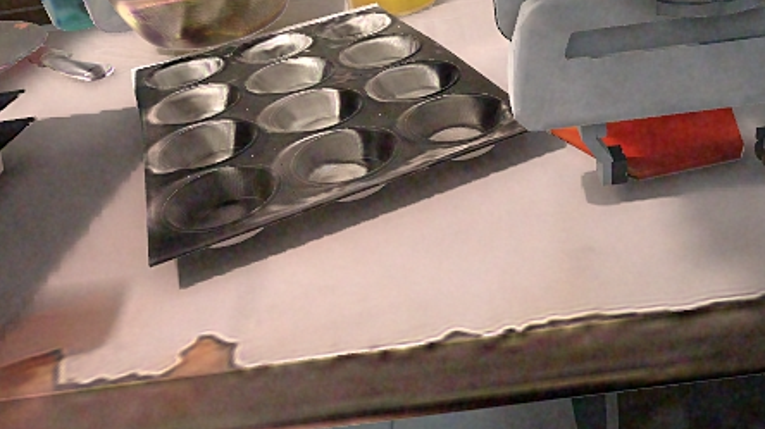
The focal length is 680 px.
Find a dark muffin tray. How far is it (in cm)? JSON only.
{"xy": [366, 116], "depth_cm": 48.9}
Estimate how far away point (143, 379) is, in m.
0.322
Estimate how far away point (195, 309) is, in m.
0.361
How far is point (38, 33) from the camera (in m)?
0.826
